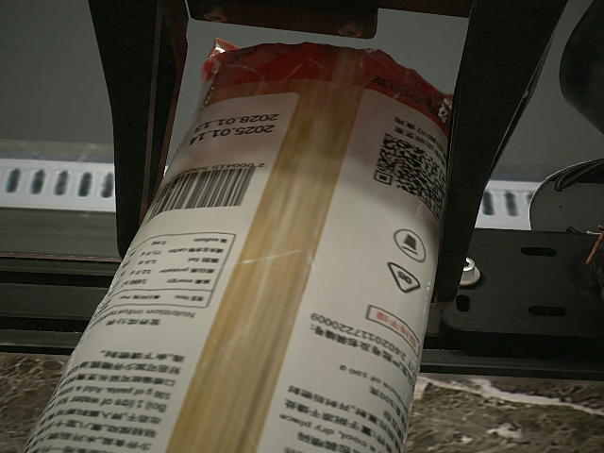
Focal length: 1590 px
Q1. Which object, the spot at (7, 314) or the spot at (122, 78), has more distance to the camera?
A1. the spot at (7, 314)

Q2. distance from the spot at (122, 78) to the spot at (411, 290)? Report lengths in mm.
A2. about 87 millimeters

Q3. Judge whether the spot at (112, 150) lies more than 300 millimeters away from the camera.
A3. yes

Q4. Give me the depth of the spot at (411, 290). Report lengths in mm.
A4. about 356 millimeters

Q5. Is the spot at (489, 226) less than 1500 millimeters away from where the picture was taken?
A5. yes

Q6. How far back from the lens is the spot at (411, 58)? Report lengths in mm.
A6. about 835 millimeters

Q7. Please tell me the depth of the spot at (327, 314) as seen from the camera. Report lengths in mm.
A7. about 336 millimeters

